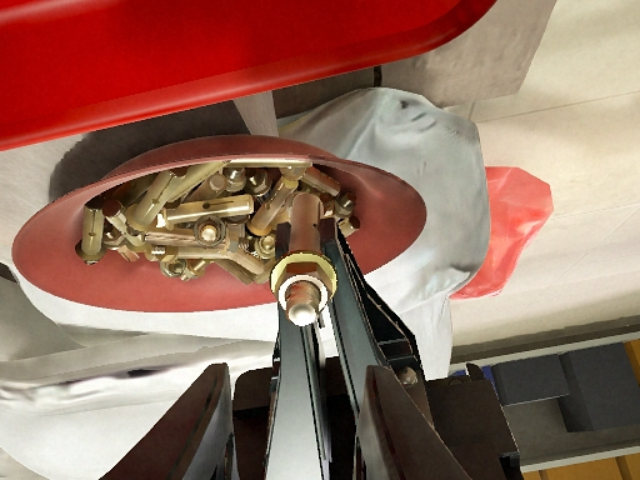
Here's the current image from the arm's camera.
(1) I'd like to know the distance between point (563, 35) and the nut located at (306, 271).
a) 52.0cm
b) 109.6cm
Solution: a
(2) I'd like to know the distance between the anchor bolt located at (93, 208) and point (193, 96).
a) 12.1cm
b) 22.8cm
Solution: a
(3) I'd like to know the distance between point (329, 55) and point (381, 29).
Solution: 1.8cm
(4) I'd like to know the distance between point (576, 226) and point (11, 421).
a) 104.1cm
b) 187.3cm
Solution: a
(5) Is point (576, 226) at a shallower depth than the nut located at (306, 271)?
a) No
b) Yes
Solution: a
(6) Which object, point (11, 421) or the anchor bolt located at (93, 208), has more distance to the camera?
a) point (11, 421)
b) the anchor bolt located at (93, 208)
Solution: a
